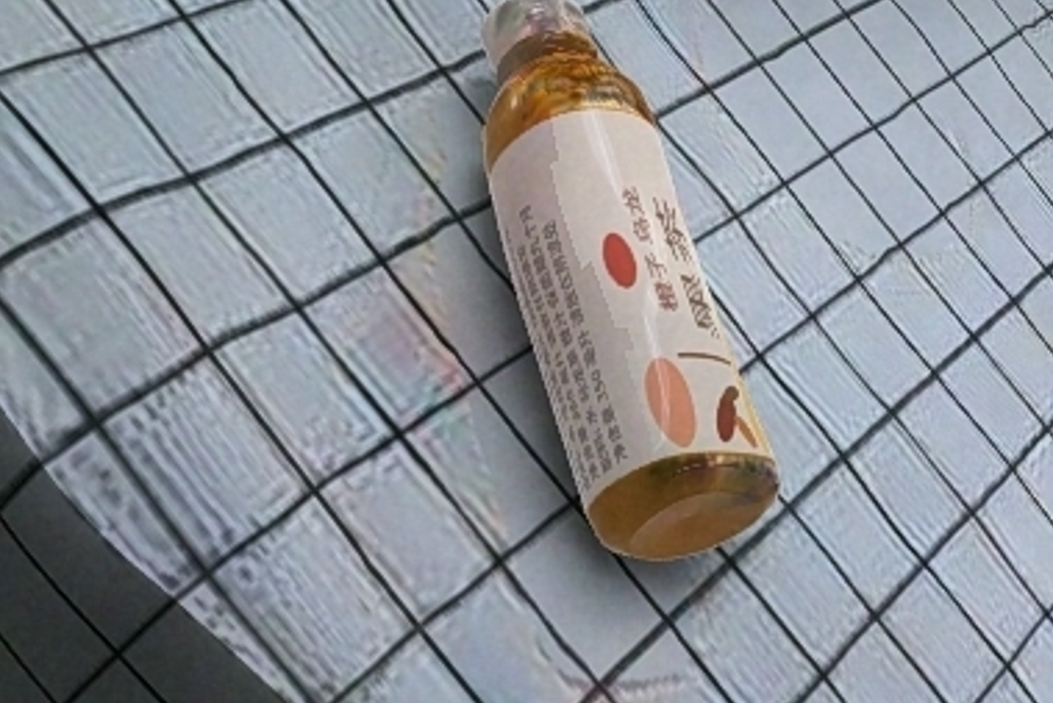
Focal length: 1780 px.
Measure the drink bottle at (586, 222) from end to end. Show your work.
Real size ≈ 17.6 cm
Edges: (521, 39), (702, 549)
Size in the image = sqrt((702 - 521)^2 + (549 - 39)^2) = 541 px
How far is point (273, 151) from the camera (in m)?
0.541
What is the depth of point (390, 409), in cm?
52.4
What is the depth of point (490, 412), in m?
0.548
